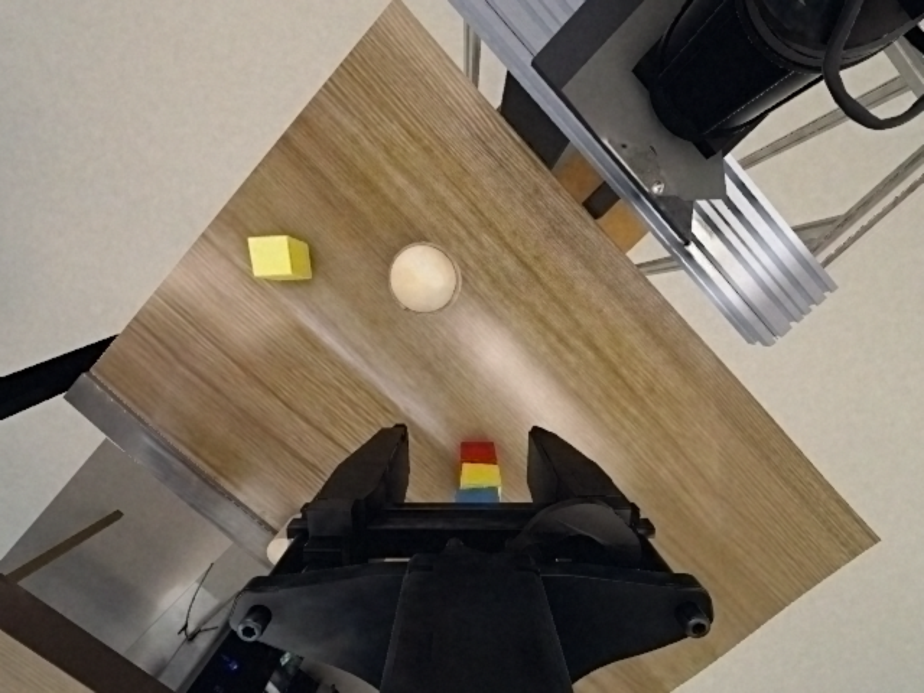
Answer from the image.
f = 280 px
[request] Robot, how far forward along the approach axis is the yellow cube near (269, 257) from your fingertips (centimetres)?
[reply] 10.5
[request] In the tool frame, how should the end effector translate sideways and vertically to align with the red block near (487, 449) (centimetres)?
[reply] right: 1.9 and down: 6.1
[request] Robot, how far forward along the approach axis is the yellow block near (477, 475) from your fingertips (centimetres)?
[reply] 8.1
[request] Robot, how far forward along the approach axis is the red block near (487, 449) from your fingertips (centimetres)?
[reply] 11.4
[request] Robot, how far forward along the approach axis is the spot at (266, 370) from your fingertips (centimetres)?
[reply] 13.2
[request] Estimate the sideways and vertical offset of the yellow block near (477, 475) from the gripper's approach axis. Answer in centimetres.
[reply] right: 0.9 and down: 6.4
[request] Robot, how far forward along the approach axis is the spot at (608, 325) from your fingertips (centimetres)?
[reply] 12.9
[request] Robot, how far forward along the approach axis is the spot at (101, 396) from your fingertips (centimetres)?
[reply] 12.9
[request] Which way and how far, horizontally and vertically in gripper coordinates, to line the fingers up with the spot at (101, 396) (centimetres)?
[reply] left: 32.5 and down: 1.8
